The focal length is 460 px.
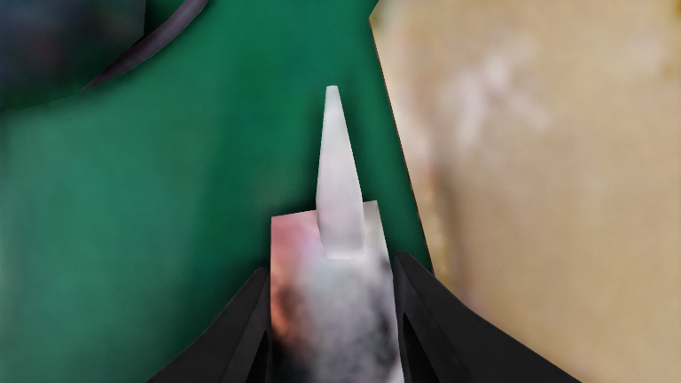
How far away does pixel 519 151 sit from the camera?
12.6 centimetres

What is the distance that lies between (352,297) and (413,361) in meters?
0.019

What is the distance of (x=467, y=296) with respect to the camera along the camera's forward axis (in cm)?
12.2

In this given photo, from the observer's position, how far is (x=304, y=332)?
0.105m

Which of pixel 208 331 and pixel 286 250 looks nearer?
pixel 208 331

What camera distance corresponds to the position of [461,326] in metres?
0.073

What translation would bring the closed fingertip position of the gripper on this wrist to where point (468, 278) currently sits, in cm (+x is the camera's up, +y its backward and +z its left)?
(-0.2, -0.7, -3.6)

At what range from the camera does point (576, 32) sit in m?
0.130

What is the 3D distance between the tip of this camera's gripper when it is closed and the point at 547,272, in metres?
0.059

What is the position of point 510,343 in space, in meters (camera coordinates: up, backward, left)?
(-0.022, -0.068, -0.025)

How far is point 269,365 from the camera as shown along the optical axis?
10.4cm

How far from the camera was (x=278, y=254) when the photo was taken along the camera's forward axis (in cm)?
10.9

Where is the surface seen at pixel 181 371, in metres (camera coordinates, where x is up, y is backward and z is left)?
(-0.027, -0.069, 0.024)

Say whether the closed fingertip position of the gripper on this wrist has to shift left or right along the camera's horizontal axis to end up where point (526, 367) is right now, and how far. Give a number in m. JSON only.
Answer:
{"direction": "right", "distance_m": 0.027}

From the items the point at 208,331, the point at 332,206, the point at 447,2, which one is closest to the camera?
the point at 208,331

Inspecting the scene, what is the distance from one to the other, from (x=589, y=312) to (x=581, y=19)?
8.2cm

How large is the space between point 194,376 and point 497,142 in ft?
0.314

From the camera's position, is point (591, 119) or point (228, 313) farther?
point (591, 119)

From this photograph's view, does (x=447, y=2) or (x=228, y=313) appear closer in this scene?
(x=228, y=313)

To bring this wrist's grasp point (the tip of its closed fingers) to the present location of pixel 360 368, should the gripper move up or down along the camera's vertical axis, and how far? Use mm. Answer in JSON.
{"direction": "down", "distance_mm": 19}

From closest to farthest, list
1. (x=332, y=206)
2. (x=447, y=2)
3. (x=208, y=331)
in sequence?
(x=208, y=331) → (x=332, y=206) → (x=447, y=2)

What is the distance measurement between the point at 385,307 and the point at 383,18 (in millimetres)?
76

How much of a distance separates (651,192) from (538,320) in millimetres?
49

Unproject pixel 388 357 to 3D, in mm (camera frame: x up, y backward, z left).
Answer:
(-39, -109, -11)

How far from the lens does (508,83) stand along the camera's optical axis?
0.417ft

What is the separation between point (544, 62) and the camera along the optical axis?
5.06 inches
